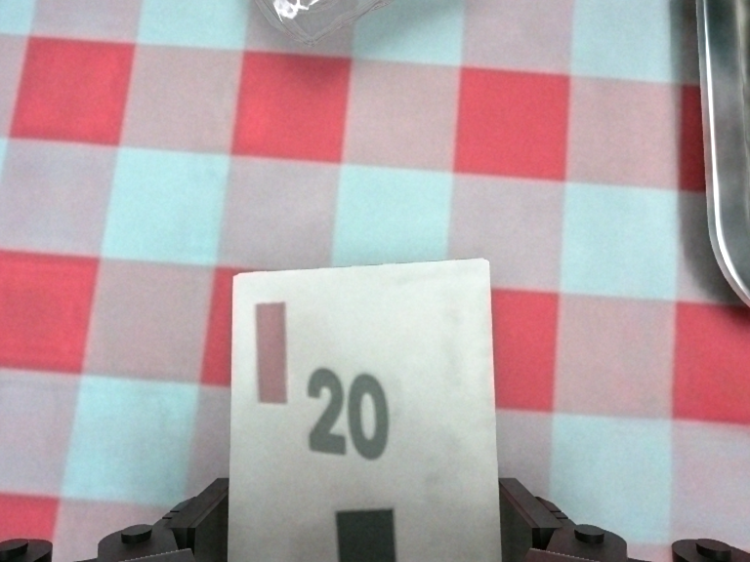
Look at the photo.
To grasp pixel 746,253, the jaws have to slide right.
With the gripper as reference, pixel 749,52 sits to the right.
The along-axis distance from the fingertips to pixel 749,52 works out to 3 cm.
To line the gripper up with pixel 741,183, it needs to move 12 cm right.
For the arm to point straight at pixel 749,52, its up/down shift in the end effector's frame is 15 cm up.
